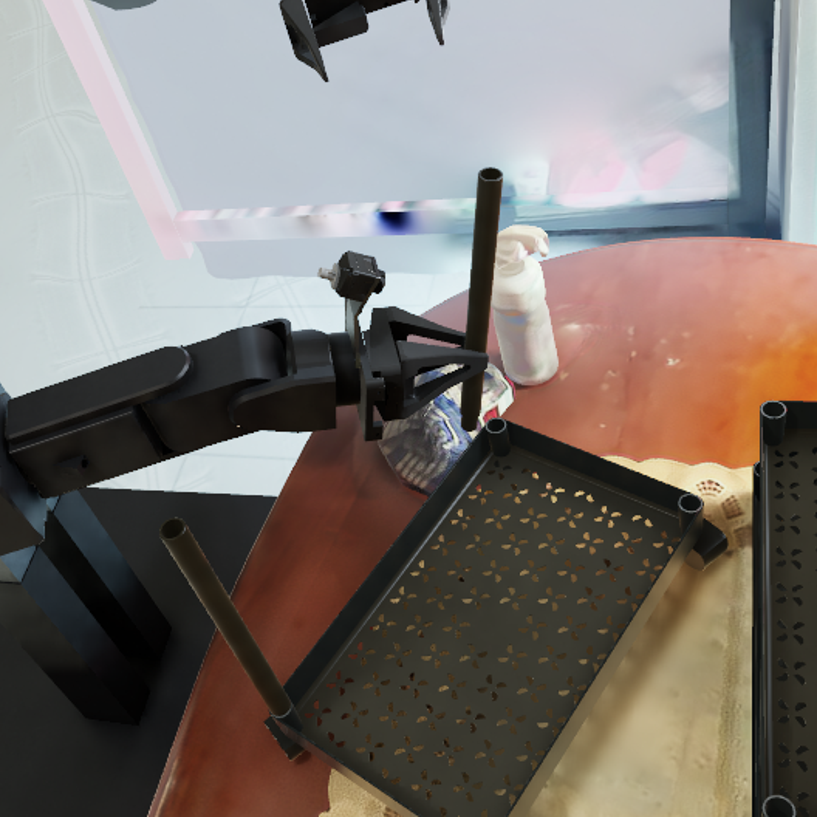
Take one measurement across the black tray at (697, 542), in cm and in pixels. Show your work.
True size ≈ 32.2 cm
Opposite edges: (371, 794), (620, 465)
Size in pixels = √((620 − 371)² + (794 − 465)²) = 413 px
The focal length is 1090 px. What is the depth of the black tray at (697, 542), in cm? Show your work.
Depth = focal length × true size ÷ size in pixels = 1090 × 32.2 ÷ 413 = 85.0 cm
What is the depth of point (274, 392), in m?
0.795
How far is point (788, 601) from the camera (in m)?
0.737
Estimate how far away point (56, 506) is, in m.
1.254
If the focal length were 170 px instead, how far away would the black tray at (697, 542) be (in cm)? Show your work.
Depth = focal length × true size ÷ size in pixels = 170 × 32.2 ÷ 413 = 13.3 cm
